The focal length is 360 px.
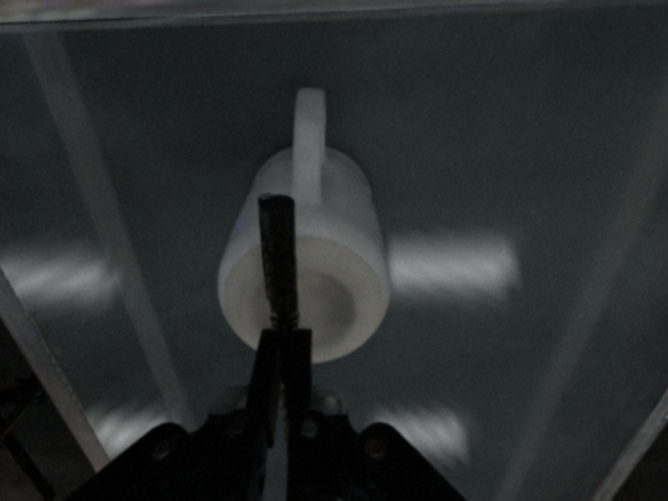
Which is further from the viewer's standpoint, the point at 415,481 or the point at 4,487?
the point at 4,487

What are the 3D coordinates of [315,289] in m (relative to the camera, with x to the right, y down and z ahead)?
(-0.009, 0.017, 0.158)

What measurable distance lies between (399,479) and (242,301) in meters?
0.09

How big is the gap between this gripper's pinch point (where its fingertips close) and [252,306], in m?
0.03

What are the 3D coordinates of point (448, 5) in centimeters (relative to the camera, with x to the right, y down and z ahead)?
(6.4, -13.9, 21.0)

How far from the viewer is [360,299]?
158mm

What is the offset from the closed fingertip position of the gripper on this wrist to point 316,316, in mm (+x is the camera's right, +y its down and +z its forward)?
(11, -9, 19)

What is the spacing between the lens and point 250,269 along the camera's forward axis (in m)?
0.15

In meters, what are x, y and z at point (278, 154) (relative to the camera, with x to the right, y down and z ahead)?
(-0.038, -0.065, 0.245)

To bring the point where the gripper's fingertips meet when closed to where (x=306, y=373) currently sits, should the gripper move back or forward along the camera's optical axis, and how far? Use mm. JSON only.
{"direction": "back", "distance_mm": 25}

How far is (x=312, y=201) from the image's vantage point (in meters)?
0.16

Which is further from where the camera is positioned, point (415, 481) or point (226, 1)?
point (226, 1)

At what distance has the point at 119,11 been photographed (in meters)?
0.20

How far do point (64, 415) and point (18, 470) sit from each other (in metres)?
0.19

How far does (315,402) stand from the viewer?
0.378 ft

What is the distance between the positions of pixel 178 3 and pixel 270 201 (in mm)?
173

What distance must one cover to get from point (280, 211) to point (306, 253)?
0.04 metres

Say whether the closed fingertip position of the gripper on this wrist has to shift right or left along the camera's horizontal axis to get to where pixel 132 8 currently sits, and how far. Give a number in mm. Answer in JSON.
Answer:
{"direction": "left", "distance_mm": 98}

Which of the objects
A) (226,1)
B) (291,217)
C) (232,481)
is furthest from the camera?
(226,1)

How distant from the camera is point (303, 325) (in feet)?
0.55

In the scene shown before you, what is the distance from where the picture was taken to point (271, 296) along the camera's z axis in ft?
0.41

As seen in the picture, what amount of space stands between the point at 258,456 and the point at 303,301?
0.224 feet

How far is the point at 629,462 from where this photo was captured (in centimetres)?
44.8

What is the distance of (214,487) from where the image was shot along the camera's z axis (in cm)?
8.7

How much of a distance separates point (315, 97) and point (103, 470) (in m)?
0.17

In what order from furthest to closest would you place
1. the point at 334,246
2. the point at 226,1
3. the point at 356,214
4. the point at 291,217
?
the point at 226,1
the point at 356,214
the point at 334,246
the point at 291,217

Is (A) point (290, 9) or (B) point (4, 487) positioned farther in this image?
(B) point (4, 487)
